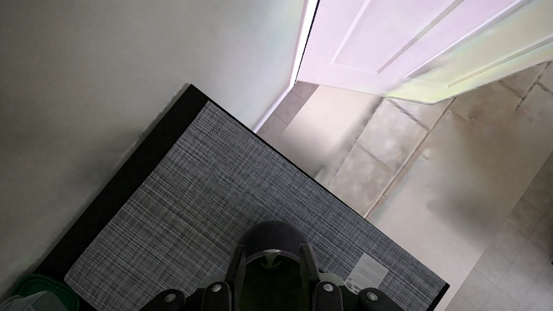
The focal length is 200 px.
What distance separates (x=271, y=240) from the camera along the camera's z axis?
0.20 metres

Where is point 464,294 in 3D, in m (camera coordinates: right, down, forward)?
(0.984, 0.731, 1.027)

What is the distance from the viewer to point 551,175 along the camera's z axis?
42.24 inches

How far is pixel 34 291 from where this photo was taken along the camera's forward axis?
279 mm

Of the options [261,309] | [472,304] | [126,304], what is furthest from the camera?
[472,304]

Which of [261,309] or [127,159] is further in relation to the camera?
[127,159]

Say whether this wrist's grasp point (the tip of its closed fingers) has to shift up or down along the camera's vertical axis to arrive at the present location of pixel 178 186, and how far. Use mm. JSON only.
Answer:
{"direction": "up", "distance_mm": 26}

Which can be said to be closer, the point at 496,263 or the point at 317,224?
the point at 317,224

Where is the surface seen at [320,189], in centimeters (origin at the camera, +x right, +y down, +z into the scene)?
(6.7, 5.2, 29.6)

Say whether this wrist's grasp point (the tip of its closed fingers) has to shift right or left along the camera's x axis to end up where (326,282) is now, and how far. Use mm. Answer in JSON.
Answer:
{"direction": "right", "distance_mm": 27}

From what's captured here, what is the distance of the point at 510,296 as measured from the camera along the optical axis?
1032 millimetres

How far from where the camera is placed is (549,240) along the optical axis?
1.05 m

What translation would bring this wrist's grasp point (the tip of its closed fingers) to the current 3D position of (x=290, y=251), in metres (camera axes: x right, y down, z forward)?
(0.016, 0.020, 0.047)

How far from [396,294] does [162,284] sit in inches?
13.57

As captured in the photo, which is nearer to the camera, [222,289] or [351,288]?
[222,289]

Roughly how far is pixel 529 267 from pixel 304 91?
4.998 feet

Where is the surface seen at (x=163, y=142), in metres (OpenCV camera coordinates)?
(-0.171, -0.019, 0.297)

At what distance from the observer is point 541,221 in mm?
1058

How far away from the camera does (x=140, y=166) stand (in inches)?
11.58

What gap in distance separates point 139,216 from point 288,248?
0.23 m

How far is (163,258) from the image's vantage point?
0.29m

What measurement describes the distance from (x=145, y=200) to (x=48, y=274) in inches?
6.79

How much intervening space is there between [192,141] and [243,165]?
85 millimetres

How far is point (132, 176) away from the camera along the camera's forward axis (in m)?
0.29

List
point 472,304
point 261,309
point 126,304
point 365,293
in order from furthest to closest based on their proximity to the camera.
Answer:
point 472,304
point 126,304
point 261,309
point 365,293

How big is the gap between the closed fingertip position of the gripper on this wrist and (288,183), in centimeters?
16.1

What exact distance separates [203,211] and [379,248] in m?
0.27
